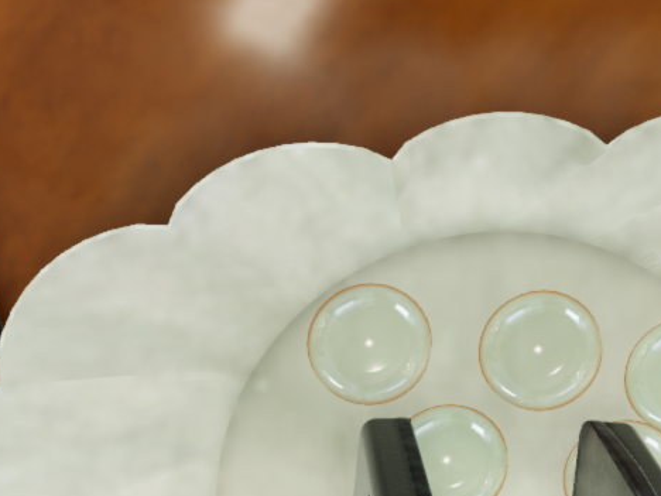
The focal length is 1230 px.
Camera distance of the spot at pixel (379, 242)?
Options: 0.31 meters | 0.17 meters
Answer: 0.17 meters
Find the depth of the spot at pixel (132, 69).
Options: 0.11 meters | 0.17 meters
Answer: 0.17 meters
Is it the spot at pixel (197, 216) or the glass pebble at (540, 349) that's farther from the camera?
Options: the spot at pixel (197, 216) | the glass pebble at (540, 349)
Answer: the glass pebble at (540, 349)
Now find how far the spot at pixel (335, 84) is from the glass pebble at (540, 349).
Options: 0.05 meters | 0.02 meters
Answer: 0.05 meters
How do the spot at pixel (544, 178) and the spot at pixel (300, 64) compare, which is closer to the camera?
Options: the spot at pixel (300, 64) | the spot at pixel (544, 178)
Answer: the spot at pixel (544, 178)
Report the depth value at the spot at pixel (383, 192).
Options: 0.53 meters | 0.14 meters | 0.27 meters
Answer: 0.14 meters
